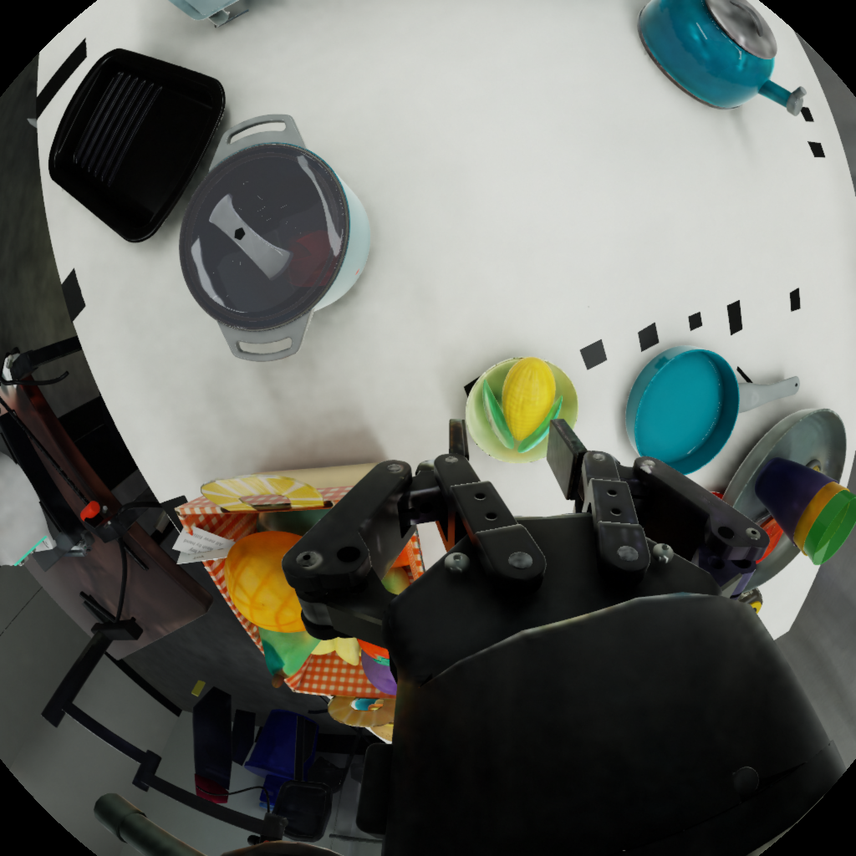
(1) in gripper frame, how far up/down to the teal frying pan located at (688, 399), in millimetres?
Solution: In the gripper frame, the vertical correction needed to align with the teal frying pan located at (688, 399) is 14 mm down.
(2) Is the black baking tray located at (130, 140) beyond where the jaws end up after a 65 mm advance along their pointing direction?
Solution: Yes
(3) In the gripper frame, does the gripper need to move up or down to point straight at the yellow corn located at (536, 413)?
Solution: In the end effector's frame, the vertical direction toward the yellow corn located at (536, 413) is down.
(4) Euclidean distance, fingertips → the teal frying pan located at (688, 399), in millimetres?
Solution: Roughly 221 mm.
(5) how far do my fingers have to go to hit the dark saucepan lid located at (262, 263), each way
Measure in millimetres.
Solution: 124 mm left, 84 mm up and 26 mm forward from the fingertips.
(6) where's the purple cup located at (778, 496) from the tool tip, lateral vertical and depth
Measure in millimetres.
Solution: 310 mm right, 90 mm down and 61 mm forward in the gripper frame.
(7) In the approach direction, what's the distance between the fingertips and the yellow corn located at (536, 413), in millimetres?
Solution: About 58 mm, forward only.
